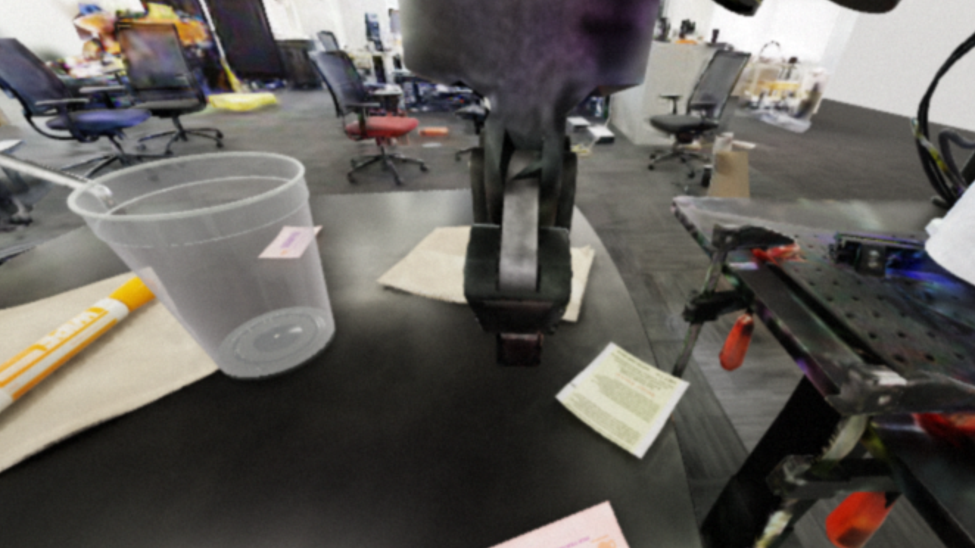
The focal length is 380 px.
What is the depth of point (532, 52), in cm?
8.6
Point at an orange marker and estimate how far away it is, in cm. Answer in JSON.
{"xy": [71, 338], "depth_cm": 22.9}
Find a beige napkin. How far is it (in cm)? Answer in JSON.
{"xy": [139, 354], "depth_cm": 23.8}
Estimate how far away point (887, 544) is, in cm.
107.4
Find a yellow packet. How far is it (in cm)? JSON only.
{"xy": [635, 388], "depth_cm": 23.1}
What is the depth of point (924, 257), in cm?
38.9
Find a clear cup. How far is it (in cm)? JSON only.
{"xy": [268, 290], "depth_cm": 19.9}
